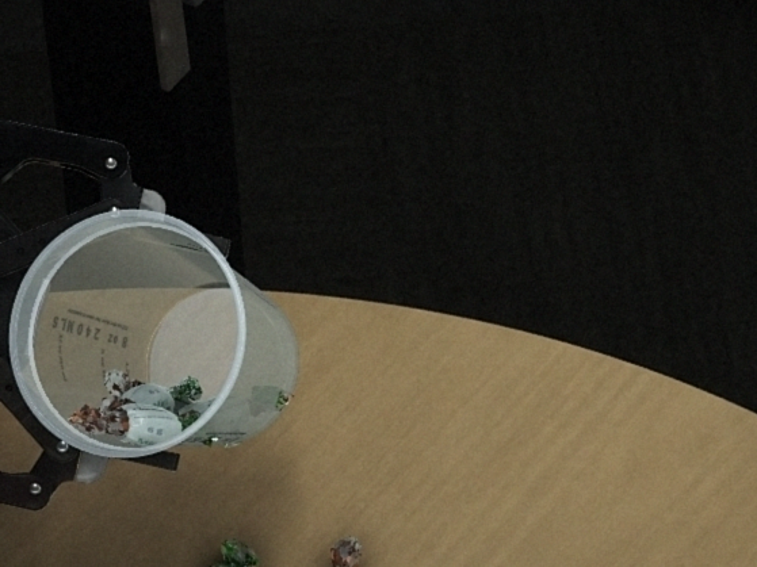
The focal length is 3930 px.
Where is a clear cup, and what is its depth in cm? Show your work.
Location: (72, 305)
Opposite edges: (60, 438), (227, 264)
Size in the image = √((227 − 60)² + (438 − 264)²) = 241 px
Real size ≈ 9.0 cm
Distance from the camera = focal length × real size ÷ size in the image = 3930 × 9.0 ÷ 241 = 146.8 cm
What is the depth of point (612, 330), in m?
2.66
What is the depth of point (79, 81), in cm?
200.8
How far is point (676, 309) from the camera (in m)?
2.68
